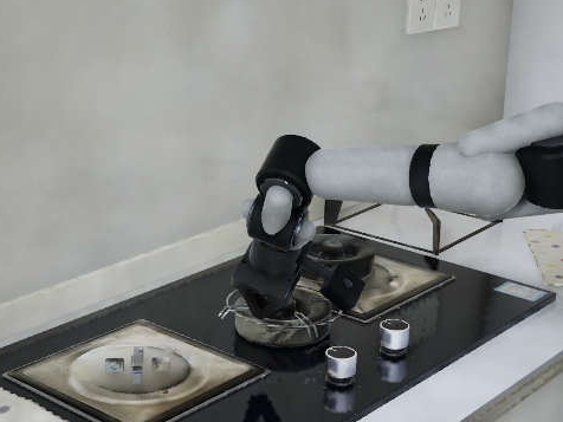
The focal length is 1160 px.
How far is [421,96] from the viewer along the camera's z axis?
217.6 cm

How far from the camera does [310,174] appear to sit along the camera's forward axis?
1195mm

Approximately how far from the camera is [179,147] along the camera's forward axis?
168.8 cm

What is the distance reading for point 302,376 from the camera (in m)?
1.392

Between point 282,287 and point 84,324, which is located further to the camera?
point 84,324

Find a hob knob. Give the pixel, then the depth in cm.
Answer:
[388,328], 144.9 cm

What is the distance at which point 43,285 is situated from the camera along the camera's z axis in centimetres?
154.1

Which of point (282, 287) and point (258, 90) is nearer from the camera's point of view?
point (282, 287)

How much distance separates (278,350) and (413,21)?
2.760ft

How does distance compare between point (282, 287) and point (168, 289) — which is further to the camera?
point (168, 289)

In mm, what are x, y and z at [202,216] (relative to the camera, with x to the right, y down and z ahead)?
(-119, 9, 1763)

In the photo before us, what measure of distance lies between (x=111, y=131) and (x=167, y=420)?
46.5 cm

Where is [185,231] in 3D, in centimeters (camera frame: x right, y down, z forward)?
(-14.4, 3.0, 173.9)

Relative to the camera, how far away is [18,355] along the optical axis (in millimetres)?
1426

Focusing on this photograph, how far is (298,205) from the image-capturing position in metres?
1.220

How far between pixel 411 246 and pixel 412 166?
75.0 cm

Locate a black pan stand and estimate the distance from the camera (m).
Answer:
(329,213), 1.951 m

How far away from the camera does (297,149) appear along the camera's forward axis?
3.983 feet

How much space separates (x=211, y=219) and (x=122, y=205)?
195mm
